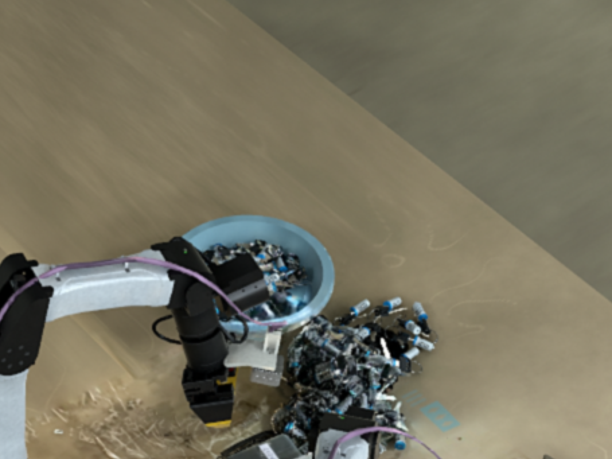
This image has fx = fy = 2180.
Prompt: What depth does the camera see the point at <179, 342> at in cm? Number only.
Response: 292

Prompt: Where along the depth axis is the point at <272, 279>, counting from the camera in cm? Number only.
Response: 328

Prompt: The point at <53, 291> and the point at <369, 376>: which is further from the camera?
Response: point at <369, 376>

